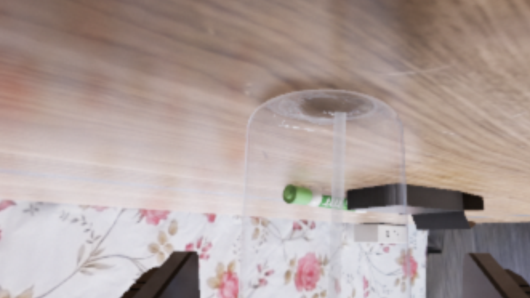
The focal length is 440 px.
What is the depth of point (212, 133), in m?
0.216
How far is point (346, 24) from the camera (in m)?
0.109
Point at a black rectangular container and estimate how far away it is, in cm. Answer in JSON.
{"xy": [420, 202], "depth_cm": 39.3}
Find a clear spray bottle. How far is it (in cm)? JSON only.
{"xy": [314, 269], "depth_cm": 12.9}
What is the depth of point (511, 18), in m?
0.105
